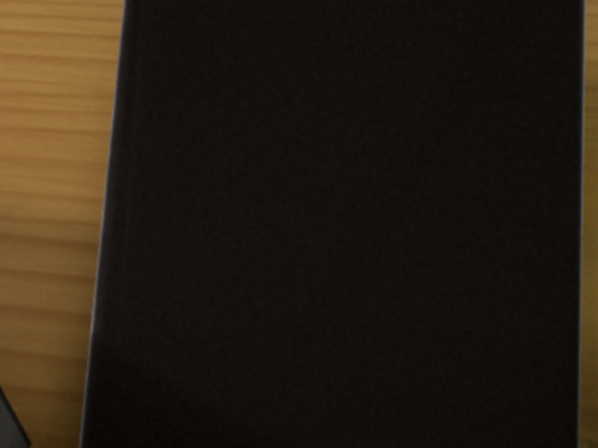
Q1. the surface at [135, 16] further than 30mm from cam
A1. yes

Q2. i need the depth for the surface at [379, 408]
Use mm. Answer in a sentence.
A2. Along the camera's viewing axis, the surface at [379, 408] is 64mm out.

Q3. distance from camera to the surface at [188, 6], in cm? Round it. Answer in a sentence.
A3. The z-distance from the camera to the surface at [188, 6] is 7cm.

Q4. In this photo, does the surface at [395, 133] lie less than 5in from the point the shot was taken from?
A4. yes

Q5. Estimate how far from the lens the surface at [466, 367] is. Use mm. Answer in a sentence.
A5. Seen from the camera, the surface at [466, 367] lies at a depth of 64mm.

